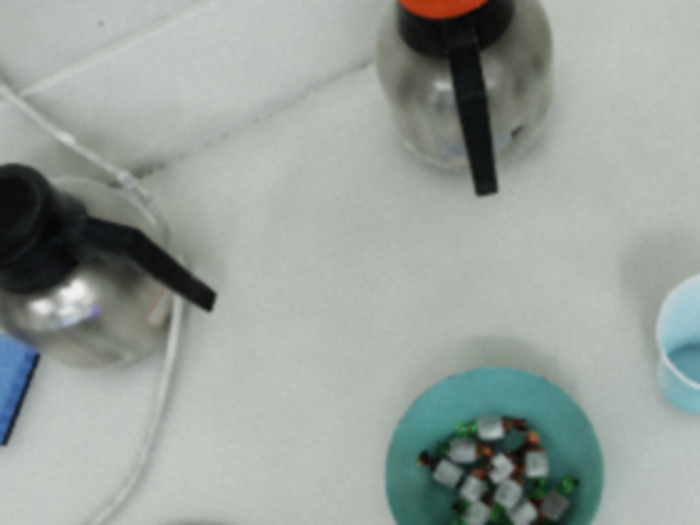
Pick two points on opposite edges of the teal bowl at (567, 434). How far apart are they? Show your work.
Actual size: about 17.2 cm
Edge pixels: (385, 475), (602, 475)
Apparent size = 602 - 385 = 217 px
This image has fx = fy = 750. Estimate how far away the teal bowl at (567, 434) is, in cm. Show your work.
Distance from the camera = focal length * actual size / apparent size = 750 * 17.2 / 217 = 59.4 cm
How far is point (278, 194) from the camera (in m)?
0.775
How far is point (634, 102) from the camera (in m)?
0.742
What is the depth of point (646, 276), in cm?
68.5
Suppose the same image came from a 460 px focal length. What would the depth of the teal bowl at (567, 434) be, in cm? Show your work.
Distance from the camera = focal length * actual size / apparent size = 460 * 17.2 / 217 = 36.5 cm
